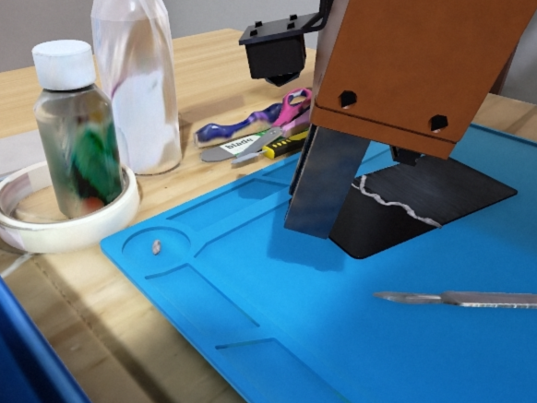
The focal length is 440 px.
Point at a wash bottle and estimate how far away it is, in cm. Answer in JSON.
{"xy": [133, 30], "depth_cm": 30.3}
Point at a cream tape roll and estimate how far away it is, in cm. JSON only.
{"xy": [4, 224], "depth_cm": 27.8}
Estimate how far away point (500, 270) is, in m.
0.267
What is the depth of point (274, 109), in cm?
44.1
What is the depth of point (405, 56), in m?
0.117
